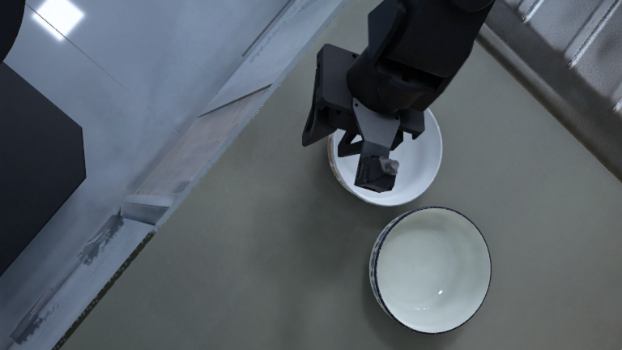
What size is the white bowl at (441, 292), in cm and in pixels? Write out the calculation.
Actual span ~ 15.6 cm
Edges: (387, 313), (475, 225)
Span in the image = sqrt((475 - 387)**2 + (313 - 225)**2) = 124 px
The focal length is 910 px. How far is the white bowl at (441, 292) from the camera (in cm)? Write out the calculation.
Depth = focal length * actual span / span in the image = 910 * 15.6 / 124 = 114.5 cm
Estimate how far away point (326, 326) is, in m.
1.124
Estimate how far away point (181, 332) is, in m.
1.071
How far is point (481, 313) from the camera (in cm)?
118.8
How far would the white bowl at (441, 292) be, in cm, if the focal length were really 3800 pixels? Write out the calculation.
Depth = focal length * actual span / span in the image = 3800 * 15.6 / 124 = 478.1 cm
